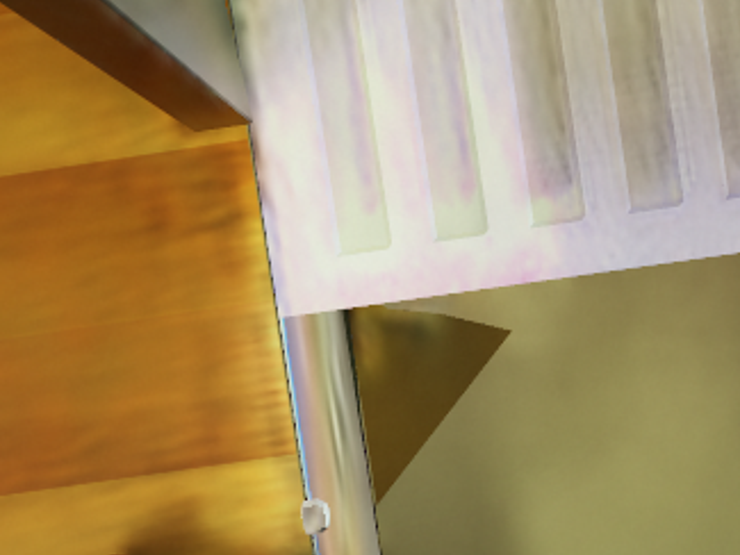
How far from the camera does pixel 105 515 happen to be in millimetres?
213

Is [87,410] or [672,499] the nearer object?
[87,410]

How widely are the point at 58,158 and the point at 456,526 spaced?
0.489 feet

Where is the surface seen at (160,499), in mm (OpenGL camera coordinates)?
(-40, -42, -211)

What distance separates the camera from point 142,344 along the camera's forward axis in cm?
21.1

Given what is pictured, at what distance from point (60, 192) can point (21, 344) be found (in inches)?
1.17

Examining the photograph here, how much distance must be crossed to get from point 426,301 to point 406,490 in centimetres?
5.2

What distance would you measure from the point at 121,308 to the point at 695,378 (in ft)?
0.517

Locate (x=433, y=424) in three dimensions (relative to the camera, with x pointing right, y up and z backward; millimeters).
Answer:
(17, -40, -298)

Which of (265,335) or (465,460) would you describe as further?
(465,460)

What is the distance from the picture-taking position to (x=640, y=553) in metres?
0.294

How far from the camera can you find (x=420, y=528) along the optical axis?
0.299 m

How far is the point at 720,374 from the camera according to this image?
0.291 meters

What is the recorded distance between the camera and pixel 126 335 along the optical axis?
212mm

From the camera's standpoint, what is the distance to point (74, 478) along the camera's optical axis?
0.699 feet

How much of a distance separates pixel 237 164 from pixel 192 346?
0.116 feet

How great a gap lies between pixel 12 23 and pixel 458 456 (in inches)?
6.18

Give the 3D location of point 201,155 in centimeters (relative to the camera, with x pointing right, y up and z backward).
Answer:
(-3.1, 2.3, -21.0)

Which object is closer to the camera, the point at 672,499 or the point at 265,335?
the point at 265,335

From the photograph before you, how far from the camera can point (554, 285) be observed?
29.5cm

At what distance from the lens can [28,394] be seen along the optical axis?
0.214m
